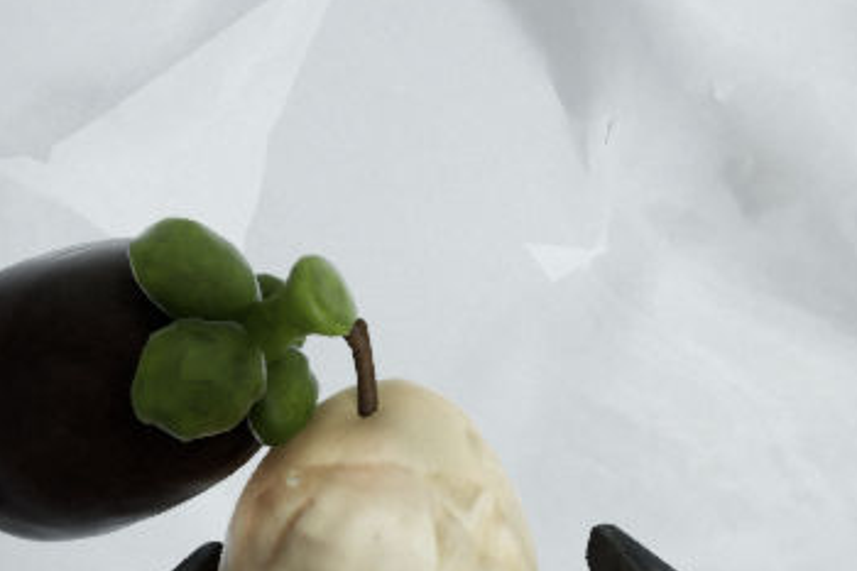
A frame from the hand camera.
I'm the arm. In my wrist camera, how far is the surface at (277,285) above or below where I'm pointing? Answer in a sentence.
Jog 6.3 cm up.
left or right of the gripper, the surface at (228,246)? Tell me briefly.
My answer: left.
Can you see if the surface at (277,285) is left of the fingertips? (yes/no)
yes
Robot self-check: advance 3 cm in gripper direction; still short of the surface at (277,285)? (yes/no)
no
